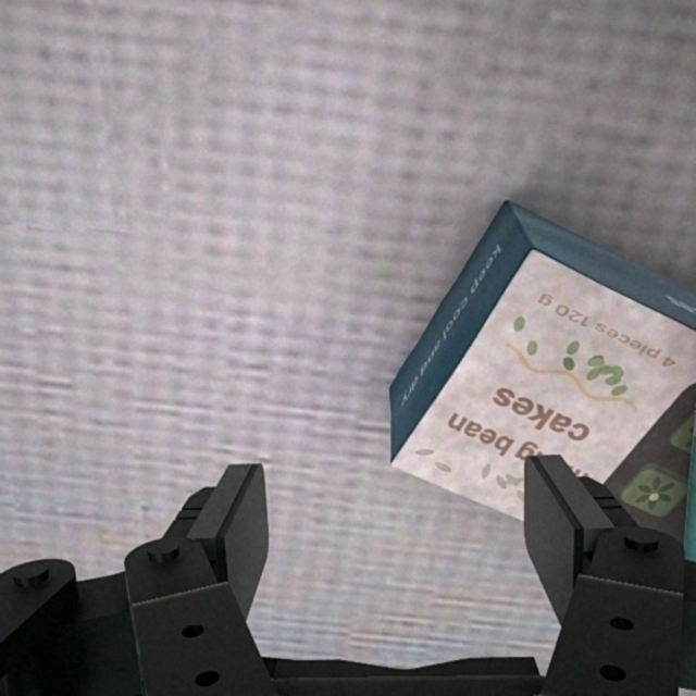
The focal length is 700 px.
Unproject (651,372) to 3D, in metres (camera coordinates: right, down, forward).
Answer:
(0.099, 0.008, 0.229)

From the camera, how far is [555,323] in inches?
8.75

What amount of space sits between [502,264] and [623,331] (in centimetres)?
4.3

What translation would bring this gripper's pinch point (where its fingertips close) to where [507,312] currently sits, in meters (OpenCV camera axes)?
(0.040, -0.045, 0.071)

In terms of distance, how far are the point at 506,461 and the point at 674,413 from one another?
0.06m

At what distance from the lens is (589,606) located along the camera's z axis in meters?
0.08

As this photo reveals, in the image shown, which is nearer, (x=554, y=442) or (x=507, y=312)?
(x=507, y=312)

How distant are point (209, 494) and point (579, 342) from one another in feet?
0.44

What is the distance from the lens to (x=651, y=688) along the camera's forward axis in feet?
0.22

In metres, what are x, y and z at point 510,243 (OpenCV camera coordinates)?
(0.054, -0.035, 0.231)

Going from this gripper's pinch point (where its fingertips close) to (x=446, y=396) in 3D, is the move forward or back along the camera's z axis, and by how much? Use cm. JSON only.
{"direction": "forward", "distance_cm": 8.7}

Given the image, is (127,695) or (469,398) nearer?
(127,695)

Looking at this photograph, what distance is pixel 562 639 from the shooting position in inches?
2.98

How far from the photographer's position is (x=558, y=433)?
0.24 m

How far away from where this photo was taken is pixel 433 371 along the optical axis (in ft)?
0.82

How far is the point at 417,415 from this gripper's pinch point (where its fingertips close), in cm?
9.9

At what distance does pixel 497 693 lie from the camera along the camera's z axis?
0.08m

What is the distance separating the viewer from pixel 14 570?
10.3cm

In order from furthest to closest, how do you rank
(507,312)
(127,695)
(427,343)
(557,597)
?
(427,343)
(507,312)
(557,597)
(127,695)

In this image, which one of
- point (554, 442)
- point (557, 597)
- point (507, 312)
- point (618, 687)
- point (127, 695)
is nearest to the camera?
point (618, 687)

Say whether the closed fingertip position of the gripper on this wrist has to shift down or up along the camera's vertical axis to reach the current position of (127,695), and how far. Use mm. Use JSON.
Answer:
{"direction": "down", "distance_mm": 18}

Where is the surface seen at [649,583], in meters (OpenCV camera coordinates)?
(0.041, 0.032, 0.095)

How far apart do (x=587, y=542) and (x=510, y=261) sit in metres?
0.12

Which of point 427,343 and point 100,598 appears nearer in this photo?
point 100,598

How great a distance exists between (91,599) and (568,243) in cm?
19.0

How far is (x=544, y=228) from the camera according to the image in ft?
0.79

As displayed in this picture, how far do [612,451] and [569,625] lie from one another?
0.18 m
